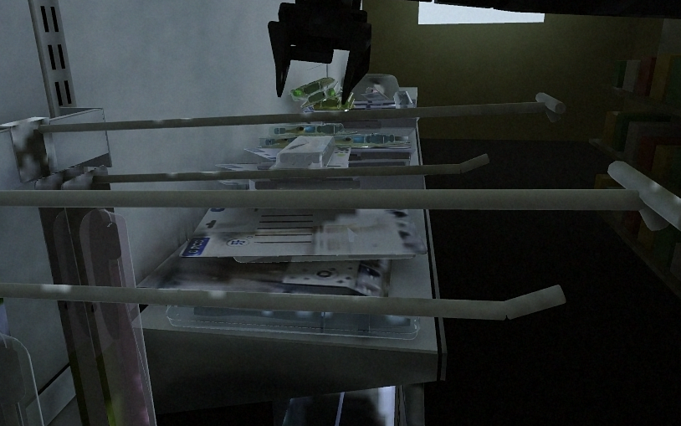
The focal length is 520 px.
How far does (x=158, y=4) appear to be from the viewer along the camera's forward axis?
0.513 meters

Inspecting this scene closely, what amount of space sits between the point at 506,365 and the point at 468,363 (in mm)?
153

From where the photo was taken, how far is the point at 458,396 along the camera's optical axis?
195.5 centimetres

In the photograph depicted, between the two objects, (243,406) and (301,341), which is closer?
(301,341)

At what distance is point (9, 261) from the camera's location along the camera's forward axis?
0.331 meters

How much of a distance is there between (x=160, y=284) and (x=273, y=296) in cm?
36.9

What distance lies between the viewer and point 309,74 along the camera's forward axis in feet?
4.070

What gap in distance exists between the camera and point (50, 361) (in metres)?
0.373

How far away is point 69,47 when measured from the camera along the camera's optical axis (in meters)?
0.383

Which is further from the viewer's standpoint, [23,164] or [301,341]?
[301,341]

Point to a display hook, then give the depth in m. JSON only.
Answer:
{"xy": [649, 202], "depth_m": 0.114}

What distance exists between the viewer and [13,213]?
33.3 centimetres

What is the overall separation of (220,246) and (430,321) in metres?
0.212

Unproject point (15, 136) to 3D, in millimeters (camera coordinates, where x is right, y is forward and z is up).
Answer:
(-180, 285, 42)

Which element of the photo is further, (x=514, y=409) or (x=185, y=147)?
(x=514, y=409)

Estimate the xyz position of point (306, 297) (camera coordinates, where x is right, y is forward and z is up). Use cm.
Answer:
(-0.9, 14.2, -2.3)

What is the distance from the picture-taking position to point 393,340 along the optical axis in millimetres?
423

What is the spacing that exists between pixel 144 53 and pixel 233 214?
0.650ft
